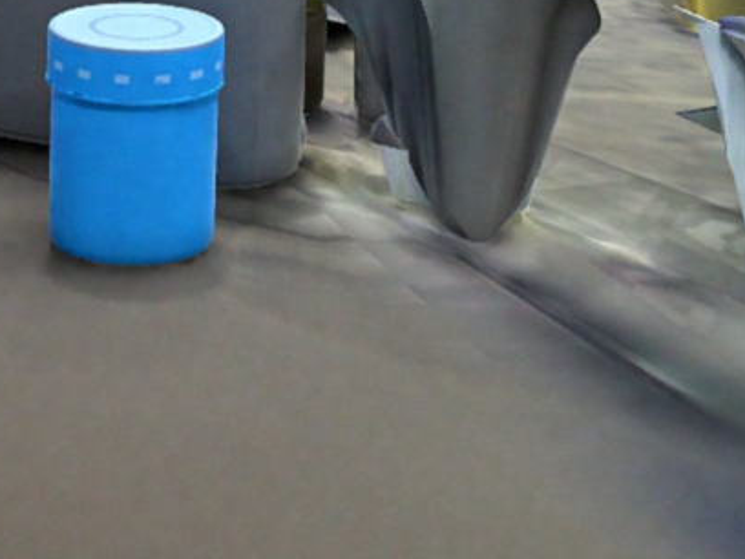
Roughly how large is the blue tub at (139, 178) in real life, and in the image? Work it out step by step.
True size ≈ 8.2 cm
Edge pixels: (49, 176), (215, 180)
Apparent size = √((215 − 49)² + (180 − 176)²) = 166 px
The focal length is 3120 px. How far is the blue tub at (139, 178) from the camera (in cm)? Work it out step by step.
Distance = focal length × true size / apparent size = 3120 × 8.2 / 166 = 154.1 cm
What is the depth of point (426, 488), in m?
1.302
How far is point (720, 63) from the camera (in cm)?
161.8
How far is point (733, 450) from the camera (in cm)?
135.7
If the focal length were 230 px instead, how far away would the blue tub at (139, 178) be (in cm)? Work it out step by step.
Distance = focal length × true size / apparent size = 230 × 8.2 / 166 = 11.4 cm
